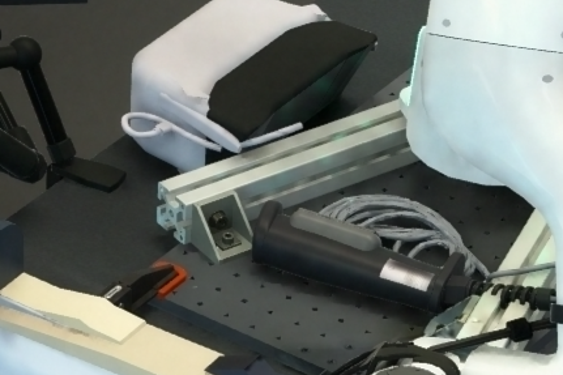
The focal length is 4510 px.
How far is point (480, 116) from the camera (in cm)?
313.4
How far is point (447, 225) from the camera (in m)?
3.714
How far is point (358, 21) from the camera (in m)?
4.006
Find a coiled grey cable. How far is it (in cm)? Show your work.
Pixel: (336, 209)
Endpoints: (346, 197), (485, 266)
Span in the image = √((485 - 346)² + (266 - 197)²) = 155 px
Actual span ≈ 13.3 cm
Distance from the camera = focal length × actual span / span in the image = 4510 × 13.3 / 155 = 387.0 cm
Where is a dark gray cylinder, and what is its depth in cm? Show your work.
Pixel: (425, 289)
Endpoints: (254, 229), (542, 310)
Span in the image = √((542 - 254)² + (310 - 229)²) = 299 px
Actual span ≈ 24.8 cm
Distance from the camera = focal length × actual span / span in the image = 4510 × 24.8 / 299 = 374.1 cm
